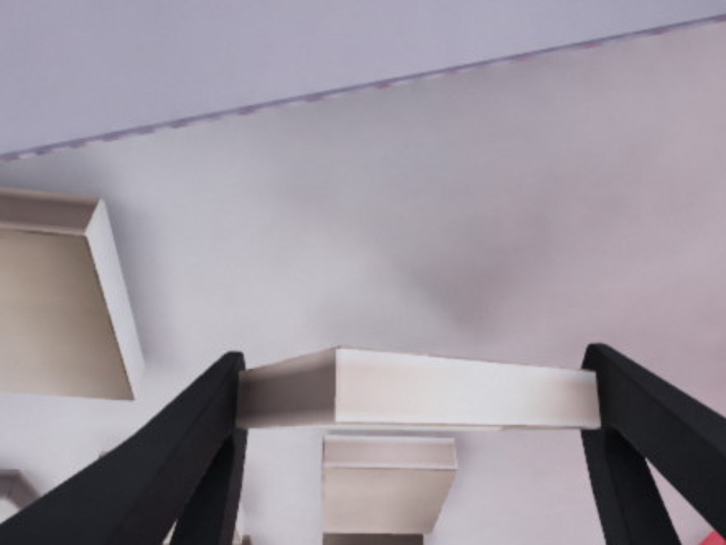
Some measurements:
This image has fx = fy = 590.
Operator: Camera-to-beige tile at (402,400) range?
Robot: Approx. 79mm.
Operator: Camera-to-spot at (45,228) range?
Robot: Approx. 95mm.
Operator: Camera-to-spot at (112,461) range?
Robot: Approx. 71mm.
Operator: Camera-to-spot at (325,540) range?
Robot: Approx. 214mm.
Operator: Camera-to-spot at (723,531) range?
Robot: Approx. 67mm.
